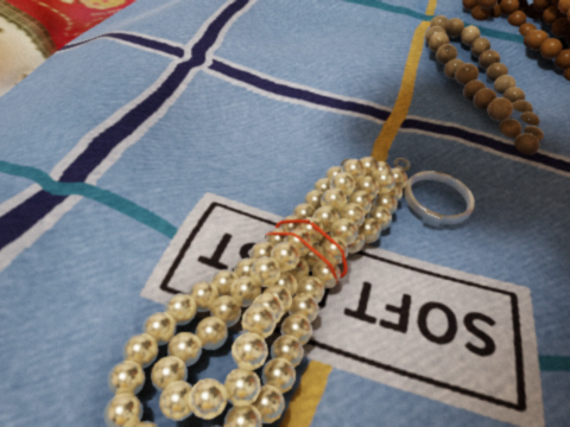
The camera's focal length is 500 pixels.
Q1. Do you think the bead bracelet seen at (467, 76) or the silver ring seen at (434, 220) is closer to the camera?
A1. The silver ring.

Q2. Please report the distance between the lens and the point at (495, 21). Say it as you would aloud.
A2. Two hundred twenty-seven millimetres.

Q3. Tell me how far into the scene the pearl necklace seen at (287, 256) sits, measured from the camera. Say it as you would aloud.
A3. One hundred seventeen millimetres.

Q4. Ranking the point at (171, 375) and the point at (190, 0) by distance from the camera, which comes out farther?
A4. The point at (190, 0).

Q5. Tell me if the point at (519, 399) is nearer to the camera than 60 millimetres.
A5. No.

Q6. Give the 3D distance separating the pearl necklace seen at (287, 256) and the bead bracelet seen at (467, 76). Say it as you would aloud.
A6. One hundred nineteen millimetres.

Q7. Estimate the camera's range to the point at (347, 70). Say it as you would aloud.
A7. One hundred ninety millimetres.

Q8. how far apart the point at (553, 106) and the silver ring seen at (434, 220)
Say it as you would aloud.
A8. Ninety millimetres.

